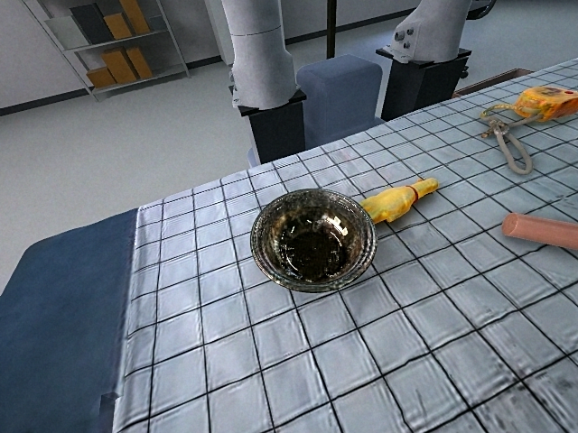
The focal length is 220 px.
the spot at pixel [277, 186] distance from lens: 34 cm
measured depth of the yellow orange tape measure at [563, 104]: 34 cm
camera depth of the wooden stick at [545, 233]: 22 cm
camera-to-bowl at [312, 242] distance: 27 cm
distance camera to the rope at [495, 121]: 36 cm
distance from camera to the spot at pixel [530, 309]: 20 cm
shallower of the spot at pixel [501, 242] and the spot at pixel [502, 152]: the spot at pixel [501, 242]
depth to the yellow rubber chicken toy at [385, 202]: 26 cm
